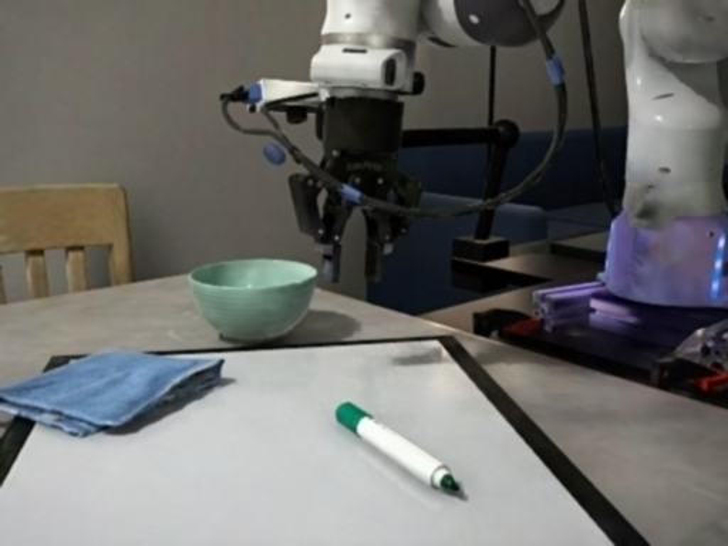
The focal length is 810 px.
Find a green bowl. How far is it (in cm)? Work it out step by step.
Pixel: (266, 309)
Endpoints: (195, 300), (311, 300)
Span in pixels = 311 - 195 = 116 px
Actual span: about 13.2 cm
Depth = focal length * actual span / span in pixels = 810 * 13.2 / 116 = 92.2 cm
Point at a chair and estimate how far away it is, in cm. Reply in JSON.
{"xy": [63, 223], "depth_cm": 127.8}
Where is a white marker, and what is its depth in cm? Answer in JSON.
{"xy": [434, 468], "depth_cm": 56.4}
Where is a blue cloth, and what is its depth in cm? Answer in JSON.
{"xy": [100, 403], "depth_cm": 68.4}
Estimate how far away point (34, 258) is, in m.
1.256
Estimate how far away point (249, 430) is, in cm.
66.5
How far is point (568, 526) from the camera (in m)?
0.521
